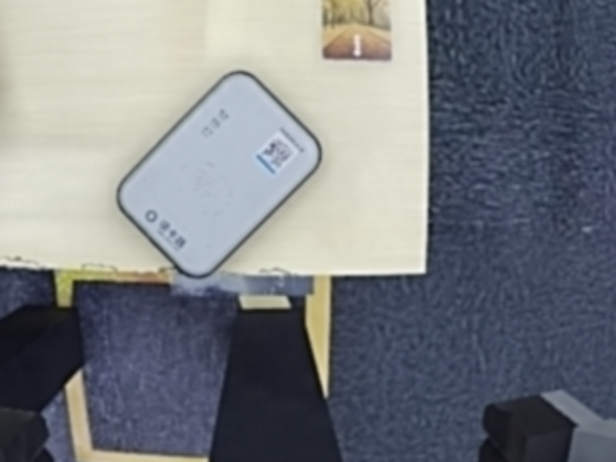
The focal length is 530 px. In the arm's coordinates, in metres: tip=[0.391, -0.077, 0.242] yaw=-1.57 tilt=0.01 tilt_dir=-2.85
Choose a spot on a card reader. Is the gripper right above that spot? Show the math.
Card reader: at (200, 188)
Going straight down, the gripper lands at: (264, 235)
Gap right in the picture ~ -0.044 m
Gap up in the picture ~ 0.036 m
Picture right, in the arm's axes = (cos(yaw), sin(yaw)) = (cos(-1.57), sin(-1.57)) = (0.001, -1.000)
Picture up, in the arm's axes = (-sin(yaw), cos(yaw)) = (1.000, 0.001)
Move = gap right * picture right + gap up * picture up = -0.044 * (0.001, -1.000) + 0.036 * (1.000, 0.001) = (0.036, 0.044) m
Goal = tip + move = (0.391, -0.077) + (0.036, 0.044) = (0.427, -0.033) m
Length of the move = sqrt(0.036**2 + 0.044**2) = 0.057 m
Lined up (within 0.02 m)? 0.057 >= 0.02, so no
